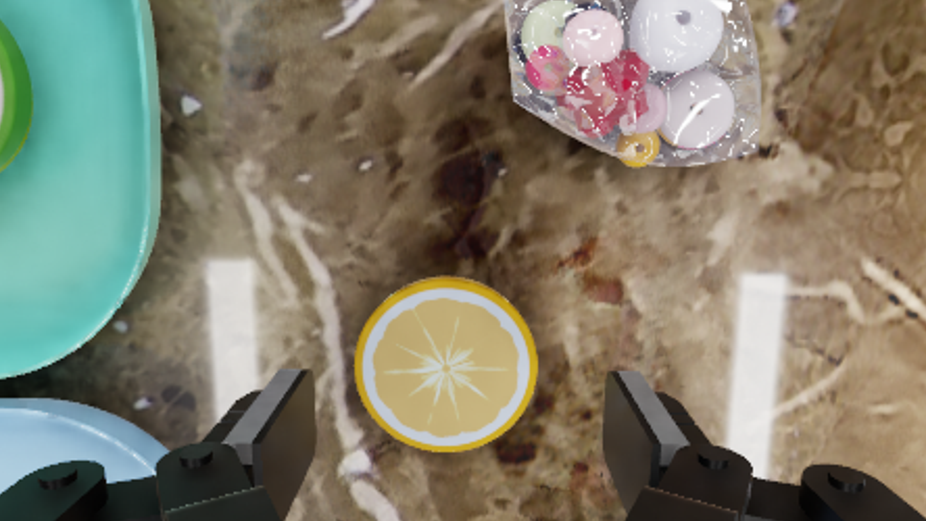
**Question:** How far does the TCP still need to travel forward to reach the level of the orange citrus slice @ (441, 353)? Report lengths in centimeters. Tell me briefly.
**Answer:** The orange citrus slice @ (441, 353): 3 centimetres.

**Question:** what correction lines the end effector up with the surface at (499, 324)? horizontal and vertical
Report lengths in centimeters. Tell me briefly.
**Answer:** Go 1 centimetre right and 1 centimetre up.

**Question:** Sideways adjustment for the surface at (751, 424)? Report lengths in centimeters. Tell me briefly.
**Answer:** Approximately 9 centimetres right.

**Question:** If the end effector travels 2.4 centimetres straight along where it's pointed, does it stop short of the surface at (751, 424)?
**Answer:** yes

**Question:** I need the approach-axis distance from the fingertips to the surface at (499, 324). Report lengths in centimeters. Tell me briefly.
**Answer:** Approximately 3 centimetres.

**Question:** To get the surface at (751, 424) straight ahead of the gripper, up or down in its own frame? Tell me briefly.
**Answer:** Move down.

